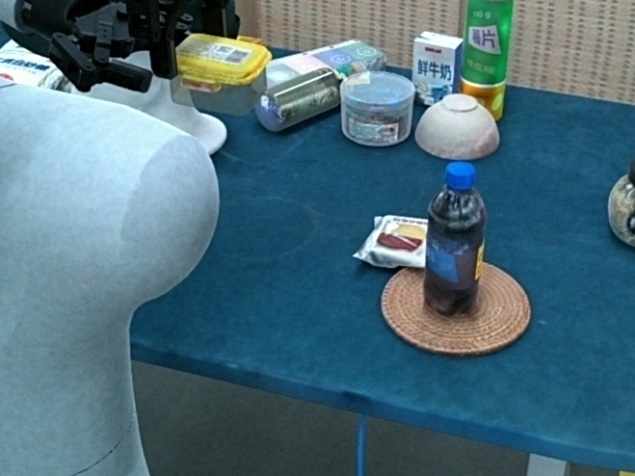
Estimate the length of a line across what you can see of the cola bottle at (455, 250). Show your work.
Actual span ≈ 5.7 cm
Edge pixels: (425, 249), (482, 252)
Span in the image = √((482 − 425)² + (252 − 249)²) = 57 px
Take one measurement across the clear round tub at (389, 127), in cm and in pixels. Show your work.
Actual span ≈ 9.6 cm
Edge pixels: (342, 121), (411, 124)
Span in the image = √((411 − 342)² + (124 − 121)²) = 69 px
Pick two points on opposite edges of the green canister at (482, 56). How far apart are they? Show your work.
Actual span ≈ 6.6 cm
Edge pixels: (461, 55), (507, 59)
Span in the image = √((507 − 461)² + (59 − 55)²) = 46 px
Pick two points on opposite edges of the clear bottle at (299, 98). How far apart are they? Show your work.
Actual span ≈ 5.8 cm
Edge pixels: (291, 79), (308, 117)
Span in the image = √((308 − 291)² + (117 − 79)²) = 42 px
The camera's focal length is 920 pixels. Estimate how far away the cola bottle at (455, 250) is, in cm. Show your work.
Distance from the camera = focal length × actual span ÷ span in the image = 920 × 5.7 ÷ 57 = 92.0 cm
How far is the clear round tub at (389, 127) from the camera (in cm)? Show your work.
Distance from the camera = focal length × actual span ÷ span in the image = 920 × 9.6 ÷ 69 = 128.0 cm
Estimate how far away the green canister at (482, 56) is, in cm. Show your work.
Distance from the camera = focal length × actual span ÷ span in the image = 920 × 6.6 ÷ 46 = 132.0 cm
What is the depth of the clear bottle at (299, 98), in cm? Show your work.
Distance from the camera = focal length × actual span ÷ span in the image = 920 × 5.8 ÷ 42 = 127.0 cm
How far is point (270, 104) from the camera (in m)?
1.254
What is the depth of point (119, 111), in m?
0.504
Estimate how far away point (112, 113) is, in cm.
49.9
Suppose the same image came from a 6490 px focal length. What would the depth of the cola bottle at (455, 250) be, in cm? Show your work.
Distance from the camera = focal length × actual span ÷ span in the image = 6490 × 5.7 ÷ 57 = 649.0 cm
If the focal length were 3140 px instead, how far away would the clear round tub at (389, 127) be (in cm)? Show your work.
Distance from the camera = focal length × actual span ÷ span in the image = 3140 × 9.6 ÷ 69 = 436.9 cm
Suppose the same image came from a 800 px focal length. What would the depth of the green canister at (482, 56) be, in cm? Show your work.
Distance from the camera = focal length × actual span ÷ span in the image = 800 × 6.6 ÷ 46 = 114.8 cm
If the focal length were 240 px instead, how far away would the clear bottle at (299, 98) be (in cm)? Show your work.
Distance from the camera = focal length × actual span ÷ span in the image = 240 × 5.8 ÷ 42 = 33.1 cm
